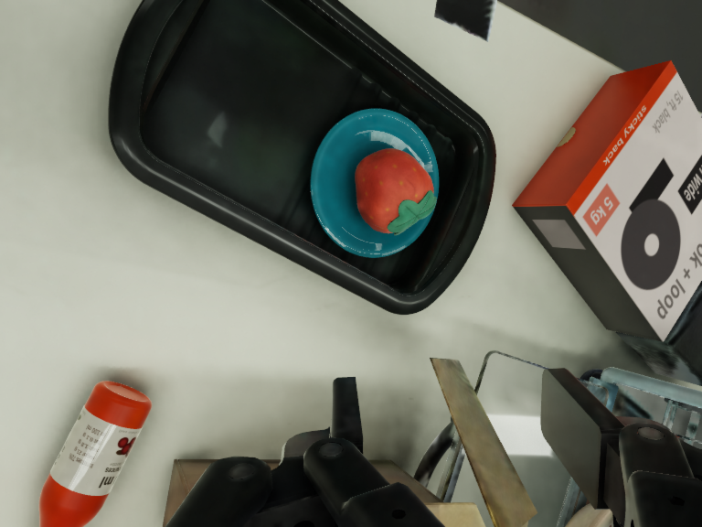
Tell me how far into the scene the stuffed strawberry at (386,196) sits, measured from the camera. About 34.2 cm.
Of the red bottle at (94,461) and point (508,131), which lies nearer to the camera? The red bottle at (94,461).
quick q: point (55,518) farther from cam than point (278,430)? No.
how far away is point (370,145) from the camera in this shot About 37.5 cm.
Give me the depth of point (280,430). About 37.4 cm.
